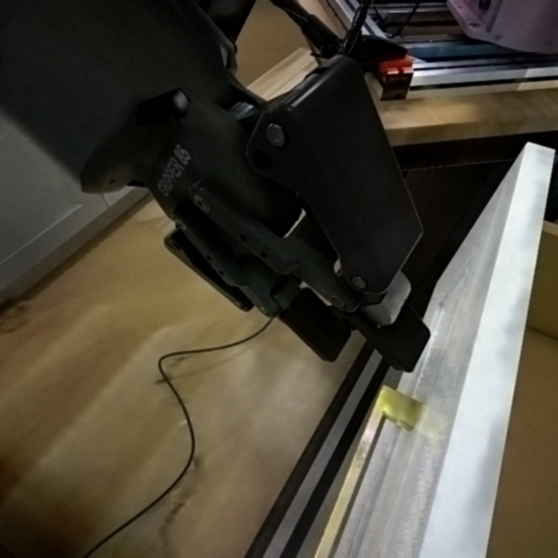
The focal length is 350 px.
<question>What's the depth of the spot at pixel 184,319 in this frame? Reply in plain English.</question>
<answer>The spot at pixel 184,319 is at a depth of 1.143 m.</answer>
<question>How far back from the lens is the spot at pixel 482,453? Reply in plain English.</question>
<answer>The depth of the spot at pixel 482,453 is 0.126 m.</answer>
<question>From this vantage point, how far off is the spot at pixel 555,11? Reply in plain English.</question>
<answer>The scene depth at the spot at pixel 555,11 is 0.465 m.</answer>
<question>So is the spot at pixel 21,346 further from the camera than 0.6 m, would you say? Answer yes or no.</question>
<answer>yes</answer>
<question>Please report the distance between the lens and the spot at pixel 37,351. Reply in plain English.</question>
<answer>The z-distance from the camera to the spot at pixel 37,351 is 1.084 m.</answer>
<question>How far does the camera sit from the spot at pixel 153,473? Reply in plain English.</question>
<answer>Looking through the camera, the spot at pixel 153,473 is about 0.888 m away.</answer>
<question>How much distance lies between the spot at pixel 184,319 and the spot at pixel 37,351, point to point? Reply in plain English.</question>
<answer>The spot at pixel 37,351 lies at a distance from the spot at pixel 184,319 of about 0.434 m.</answer>
